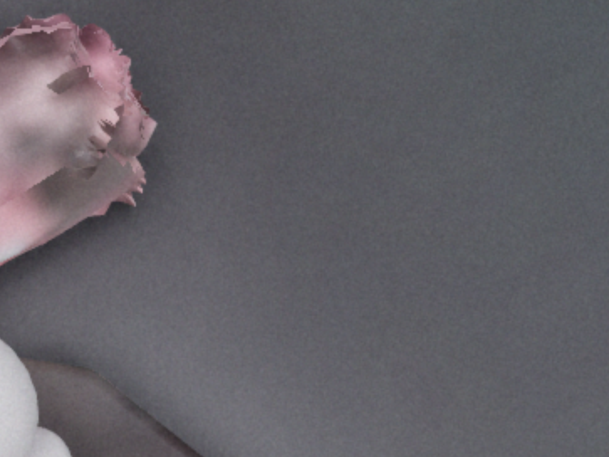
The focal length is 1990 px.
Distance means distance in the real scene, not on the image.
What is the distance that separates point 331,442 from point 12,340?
61mm

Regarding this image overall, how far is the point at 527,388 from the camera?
37.1 centimetres

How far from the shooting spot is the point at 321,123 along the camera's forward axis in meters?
0.386

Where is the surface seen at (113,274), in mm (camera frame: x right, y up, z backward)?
(-36, -9, -371)

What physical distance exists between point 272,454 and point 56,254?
0.055 metres

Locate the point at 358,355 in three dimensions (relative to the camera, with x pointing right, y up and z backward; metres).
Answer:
(0.010, -0.023, -0.370)

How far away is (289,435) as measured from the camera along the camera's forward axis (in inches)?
14.29

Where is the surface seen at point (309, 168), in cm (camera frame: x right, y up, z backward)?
(0.1, 1.1, -38.2)

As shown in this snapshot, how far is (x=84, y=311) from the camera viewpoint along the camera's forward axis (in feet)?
1.205

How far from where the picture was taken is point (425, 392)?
1.210 ft

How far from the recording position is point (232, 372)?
0.366 meters

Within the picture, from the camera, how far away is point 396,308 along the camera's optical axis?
0.374m

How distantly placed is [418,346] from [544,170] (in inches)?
1.73

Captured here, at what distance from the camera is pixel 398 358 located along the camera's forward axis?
0.370 meters

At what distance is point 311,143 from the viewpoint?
1.261 ft

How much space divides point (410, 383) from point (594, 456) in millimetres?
35
